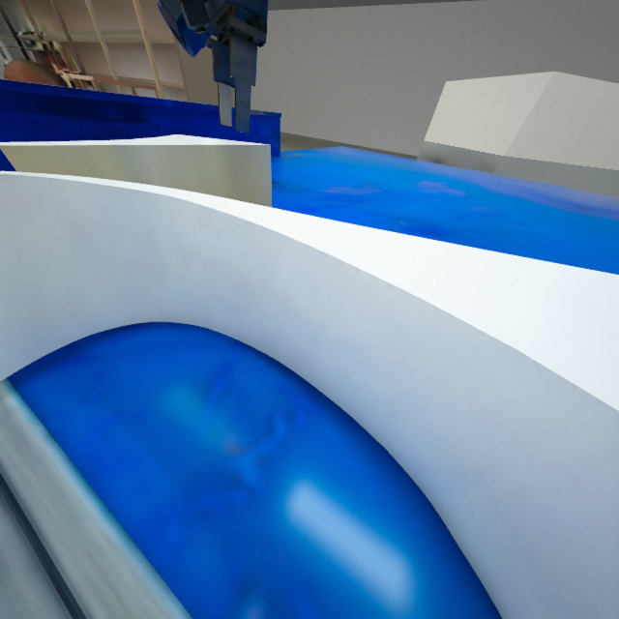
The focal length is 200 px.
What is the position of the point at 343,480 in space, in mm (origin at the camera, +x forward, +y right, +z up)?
(121, 20, -101)

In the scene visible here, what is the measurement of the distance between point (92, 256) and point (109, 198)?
0.047m

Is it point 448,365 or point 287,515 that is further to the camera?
point 287,515

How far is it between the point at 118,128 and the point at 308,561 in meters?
0.794

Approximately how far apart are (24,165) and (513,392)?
0.374 meters

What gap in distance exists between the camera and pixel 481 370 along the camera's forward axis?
70mm

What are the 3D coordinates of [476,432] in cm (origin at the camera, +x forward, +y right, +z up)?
(8.0, 6.5, -4.8)

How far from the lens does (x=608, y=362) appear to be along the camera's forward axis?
0.060 metres

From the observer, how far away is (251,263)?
12.2cm

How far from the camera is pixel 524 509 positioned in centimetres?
7.4

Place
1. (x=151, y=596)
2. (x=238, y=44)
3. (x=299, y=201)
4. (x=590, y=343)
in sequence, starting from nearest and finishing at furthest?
(x=590, y=343) → (x=151, y=596) → (x=238, y=44) → (x=299, y=201)

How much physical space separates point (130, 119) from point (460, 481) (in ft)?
2.701

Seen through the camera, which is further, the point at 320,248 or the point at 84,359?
the point at 84,359

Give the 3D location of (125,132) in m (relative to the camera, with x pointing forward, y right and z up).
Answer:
(0.487, -0.439, 0.420)

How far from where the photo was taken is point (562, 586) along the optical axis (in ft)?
0.226

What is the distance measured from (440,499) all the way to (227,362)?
0.161 m

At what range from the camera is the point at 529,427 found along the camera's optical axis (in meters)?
0.065

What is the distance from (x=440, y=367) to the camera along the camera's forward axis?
0.080 m

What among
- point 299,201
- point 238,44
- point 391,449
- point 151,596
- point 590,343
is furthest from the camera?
point 299,201

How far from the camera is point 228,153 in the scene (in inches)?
12.17

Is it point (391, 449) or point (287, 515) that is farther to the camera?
point (391, 449)

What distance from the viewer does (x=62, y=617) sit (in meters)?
0.081

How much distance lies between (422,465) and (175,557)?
129 millimetres
